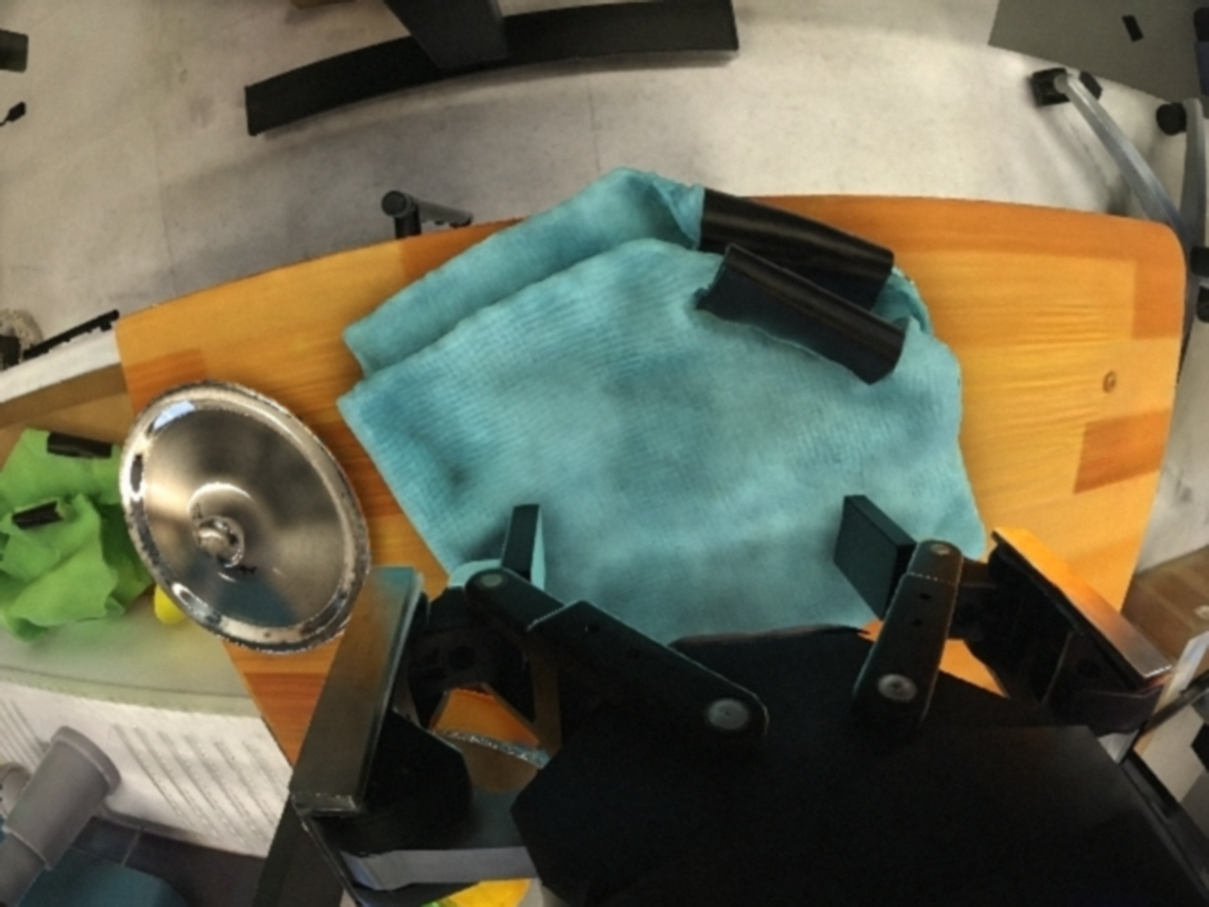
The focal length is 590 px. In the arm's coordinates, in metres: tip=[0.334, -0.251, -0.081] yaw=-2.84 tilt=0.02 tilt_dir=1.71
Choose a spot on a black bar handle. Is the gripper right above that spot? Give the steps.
Black bar handle: pixel (410, 210)
Going straight down, the gripper lands at: (681, 496)
Gap right in the picture: about -0.117 m
Gap up in the picture: about 0.100 m
Picture right, in the arm's axes = (cos(yaw), sin(yaw)) = (cos(-2.84), sin(-2.84)) = (-0.955, -0.297)
Picture up, in the arm's axes = (-sin(yaw), cos(yaw)) = (0.297, -0.955)
Move = gap right * picture right + gap up * picture up = -0.117 * (-0.955, -0.297) + 0.100 * (0.297, -0.955) = (0.141, -0.061) m
Goal = tip + move = (0.334, -0.251) + (0.141, -0.061) = (0.475, -0.312) m
Length of the move = sqrt(0.141^2 + (-0.061)^2) = 0.154 m
Lined up (within 0.02 m)? 0.154 >= 0.02, so no
